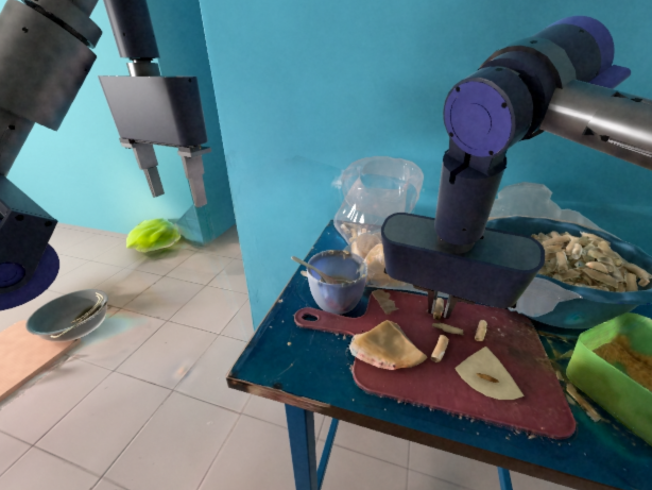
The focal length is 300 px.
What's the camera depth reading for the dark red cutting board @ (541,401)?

336 millimetres.

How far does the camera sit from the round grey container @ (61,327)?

1438 millimetres.

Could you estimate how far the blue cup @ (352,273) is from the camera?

509 millimetres.

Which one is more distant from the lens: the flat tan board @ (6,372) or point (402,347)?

The flat tan board @ (6,372).

